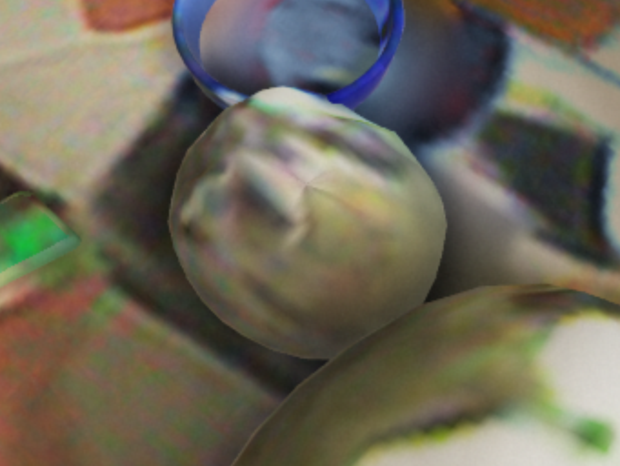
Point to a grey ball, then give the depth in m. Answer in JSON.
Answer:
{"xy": [311, 250], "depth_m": 0.136}

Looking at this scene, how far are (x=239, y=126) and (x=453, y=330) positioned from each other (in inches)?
2.90

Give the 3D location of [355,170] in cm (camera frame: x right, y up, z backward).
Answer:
(1.1, 1.4, -13.9)

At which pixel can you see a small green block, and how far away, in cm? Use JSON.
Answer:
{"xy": [8, 237], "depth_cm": 15.7}

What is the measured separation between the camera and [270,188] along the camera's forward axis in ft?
0.452

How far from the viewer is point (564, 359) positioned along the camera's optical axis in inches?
3.28

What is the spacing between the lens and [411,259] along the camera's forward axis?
0.138 meters

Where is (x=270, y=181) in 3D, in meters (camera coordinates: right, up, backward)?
(-0.009, 0.012, -0.137)

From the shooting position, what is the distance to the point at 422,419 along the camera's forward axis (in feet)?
0.285

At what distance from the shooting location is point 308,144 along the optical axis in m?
0.141

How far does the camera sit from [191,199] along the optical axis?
14.1 cm

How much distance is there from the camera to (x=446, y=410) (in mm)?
86

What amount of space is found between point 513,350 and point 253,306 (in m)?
0.067

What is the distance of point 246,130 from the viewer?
0.143 meters
